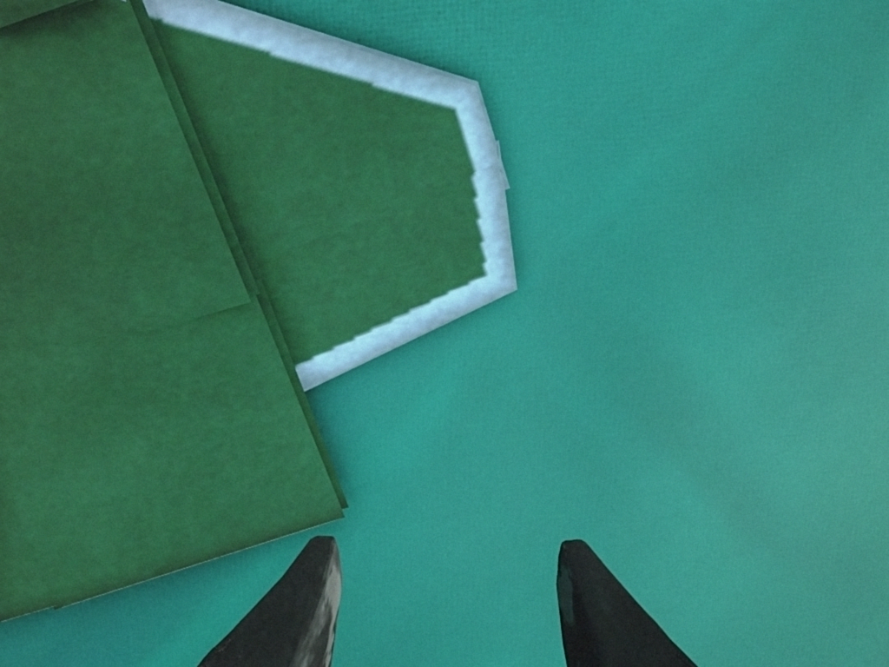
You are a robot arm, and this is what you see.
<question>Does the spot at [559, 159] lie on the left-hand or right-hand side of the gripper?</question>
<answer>right</answer>
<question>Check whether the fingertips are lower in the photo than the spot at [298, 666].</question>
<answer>no</answer>
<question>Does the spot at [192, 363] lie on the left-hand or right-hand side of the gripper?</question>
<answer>left</answer>
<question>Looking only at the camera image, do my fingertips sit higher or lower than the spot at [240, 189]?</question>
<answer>lower</answer>
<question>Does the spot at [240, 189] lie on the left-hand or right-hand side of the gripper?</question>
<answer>left</answer>
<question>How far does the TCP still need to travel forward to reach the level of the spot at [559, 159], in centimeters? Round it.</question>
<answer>approximately 12 centimeters</answer>
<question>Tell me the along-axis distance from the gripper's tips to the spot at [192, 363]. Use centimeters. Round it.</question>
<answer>approximately 8 centimeters</answer>
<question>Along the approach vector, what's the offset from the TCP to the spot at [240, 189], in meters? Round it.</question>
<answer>approximately 0.10 meters</answer>
